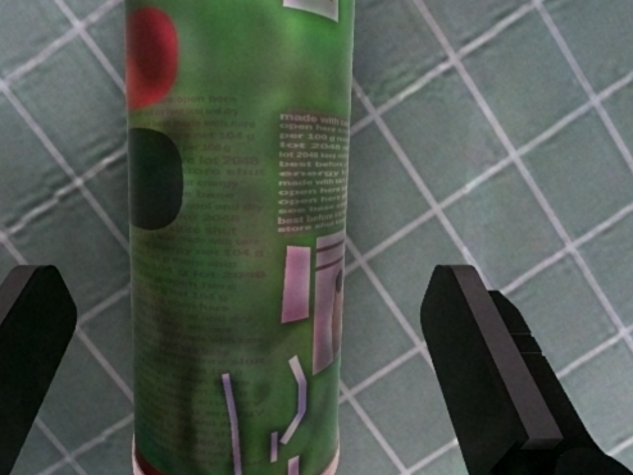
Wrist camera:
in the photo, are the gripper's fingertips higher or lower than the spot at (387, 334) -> higher
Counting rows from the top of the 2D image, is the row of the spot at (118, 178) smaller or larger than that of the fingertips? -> smaller
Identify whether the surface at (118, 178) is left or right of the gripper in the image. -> left
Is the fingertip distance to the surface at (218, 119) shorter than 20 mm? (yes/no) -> no
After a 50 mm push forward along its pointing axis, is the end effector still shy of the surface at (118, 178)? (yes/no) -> yes
